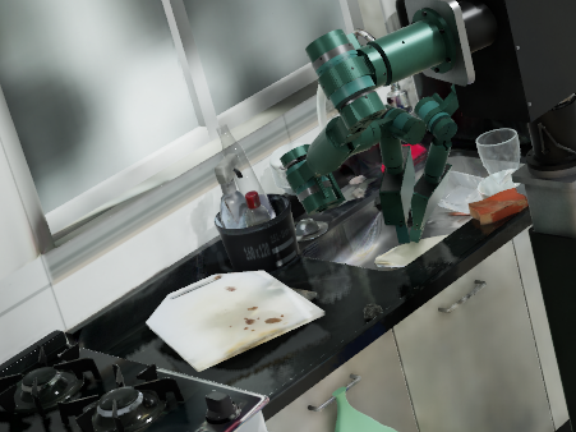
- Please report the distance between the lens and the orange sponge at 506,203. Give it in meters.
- 3.58 metres.
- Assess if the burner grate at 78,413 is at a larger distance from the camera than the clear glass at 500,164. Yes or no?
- No.
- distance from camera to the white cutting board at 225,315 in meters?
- 3.42 metres.
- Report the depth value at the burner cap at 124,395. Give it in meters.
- 3.10 metres.
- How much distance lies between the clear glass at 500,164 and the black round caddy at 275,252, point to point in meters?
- 0.55 metres.
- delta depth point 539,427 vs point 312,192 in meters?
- 0.59 metres.
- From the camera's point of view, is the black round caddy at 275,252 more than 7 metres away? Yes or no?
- No.
